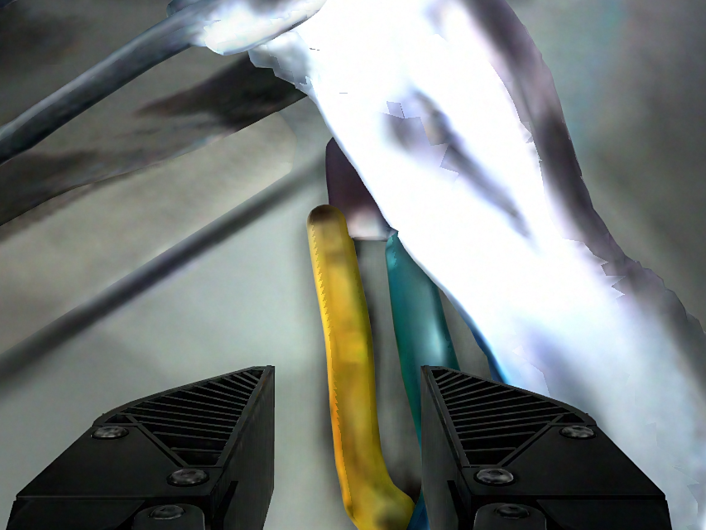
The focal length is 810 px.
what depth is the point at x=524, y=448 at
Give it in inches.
4.5in
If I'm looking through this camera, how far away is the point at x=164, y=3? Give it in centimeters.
15.5cm
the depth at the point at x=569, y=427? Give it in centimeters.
12.2cm
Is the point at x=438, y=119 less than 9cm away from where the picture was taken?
no
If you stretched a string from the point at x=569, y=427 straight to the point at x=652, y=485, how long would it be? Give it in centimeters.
2.3cm
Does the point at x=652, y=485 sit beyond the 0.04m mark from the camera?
yes
